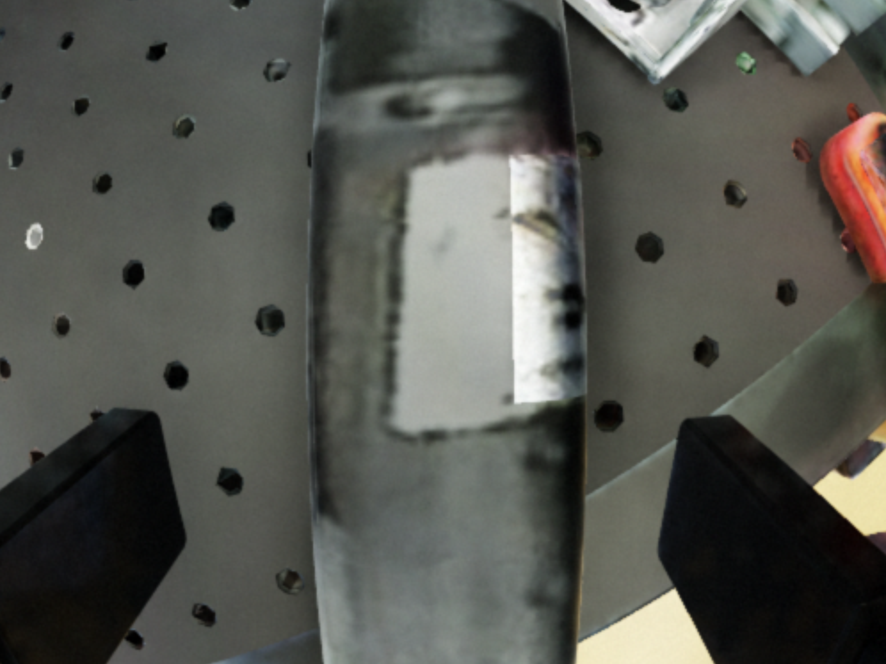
Need the left-right offset of the surface at (853, 257) wrt the fingertips. Answer in millimeters. Positive means right. Answer: 104
Give the up/down error between the gripper's forward axis and the surface at (853, 257), measured in the wrist camera view. Answer in millimeters. Use signs: + is up. Answer: 25
Would a 20 mm advance of the TCP along its approach vector fall short of the surface at (853, 257)? Answer: yes
